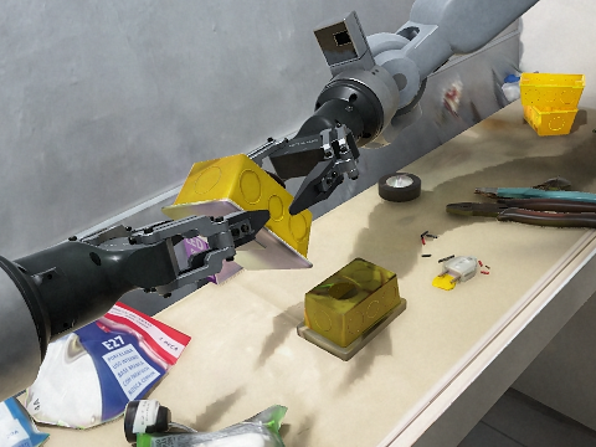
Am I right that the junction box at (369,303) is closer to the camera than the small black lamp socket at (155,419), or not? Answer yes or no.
no

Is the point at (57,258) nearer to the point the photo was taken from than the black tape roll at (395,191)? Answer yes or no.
yes

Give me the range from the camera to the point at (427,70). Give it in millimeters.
It's roughly 632 mm from the lens.

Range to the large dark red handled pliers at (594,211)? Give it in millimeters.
Close to 826 mm.

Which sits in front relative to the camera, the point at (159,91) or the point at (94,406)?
It's the point at (94,406).

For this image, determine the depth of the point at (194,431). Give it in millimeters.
It's 542 mm away.

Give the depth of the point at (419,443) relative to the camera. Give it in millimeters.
Looks like 549 mm.

